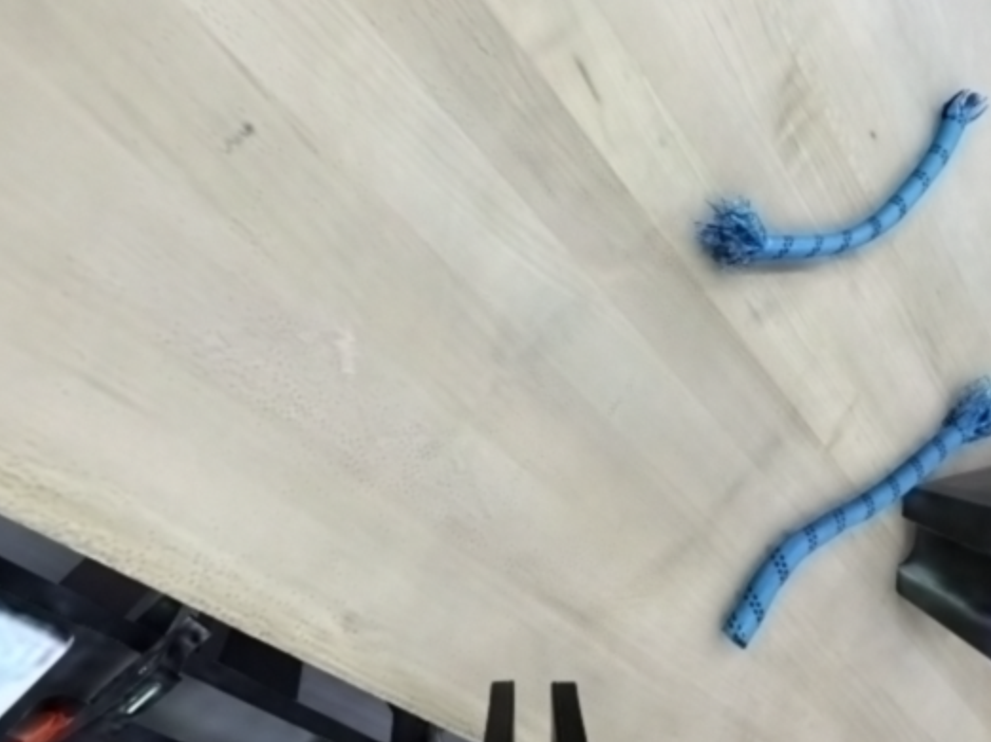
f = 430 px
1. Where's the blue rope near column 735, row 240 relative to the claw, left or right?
Right
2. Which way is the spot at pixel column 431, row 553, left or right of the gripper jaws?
Left
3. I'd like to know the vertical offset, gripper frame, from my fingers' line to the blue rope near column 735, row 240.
Up: 16.9 cm
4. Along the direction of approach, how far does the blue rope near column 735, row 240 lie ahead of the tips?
5.7 cm
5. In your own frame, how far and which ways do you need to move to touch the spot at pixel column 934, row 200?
Right: 27.0 cm, up: 22.7 cm, forward: 13.5 cm
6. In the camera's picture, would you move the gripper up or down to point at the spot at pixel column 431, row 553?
Up
